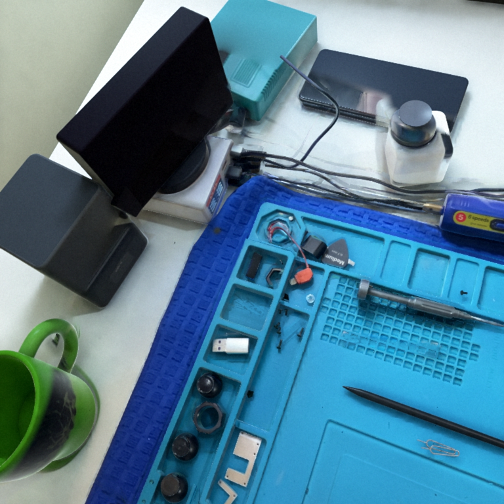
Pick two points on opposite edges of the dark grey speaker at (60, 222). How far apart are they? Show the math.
Physical size ≈ 13.4 cm
Opposite edges: (3, 187), (133, 266)
Size in pixels = sqrt((133 - 3)^2 + (266 - 187)^2) = 152 px
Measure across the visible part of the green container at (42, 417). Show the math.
Physical size ≈ 11.3 cm
Opposite edges: (47, 319), (47, 465)
Size in pixels = 465 - 319 = 146 px
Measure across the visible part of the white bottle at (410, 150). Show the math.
Physical size ≈ 6.6 cm
Opposite edges: (385, 156), (452, 143)
Size in pixels = sqrt((452 - 385)^2 + (156 - 143)^2) = 68 px
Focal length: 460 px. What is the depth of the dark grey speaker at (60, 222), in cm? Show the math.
Depth = focal length * physical size / size in pixels = 460 * 13.4 / 152 = 40.6 cm
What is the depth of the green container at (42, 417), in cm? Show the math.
Depth = focal length * physical size / size in pixels = 460 * 11.3 / 146 = 35.6 cm
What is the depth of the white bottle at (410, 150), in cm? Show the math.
Depth = focal length * physical size / size in pixels = 460 * 6.6 / 68 = 44.6 cm
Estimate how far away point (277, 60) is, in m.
0.50
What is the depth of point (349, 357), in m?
0.40
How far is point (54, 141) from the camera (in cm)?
60.8
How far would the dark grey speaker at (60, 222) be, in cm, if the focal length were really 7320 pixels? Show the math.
Depth = focal length * physical size / size in pixels = 7320 * 13.4 / 152 = 645.3 cm
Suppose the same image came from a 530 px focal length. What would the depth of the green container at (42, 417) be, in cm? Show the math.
Depth = focal length * physical size / size in pixels = 530 * 11.3 / 146 = 41.0 cm
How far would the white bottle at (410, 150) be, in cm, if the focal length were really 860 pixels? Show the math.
Depth = focal length * physical size / size in pixels = 860 * 6.6 / 68 = 83.5 cm
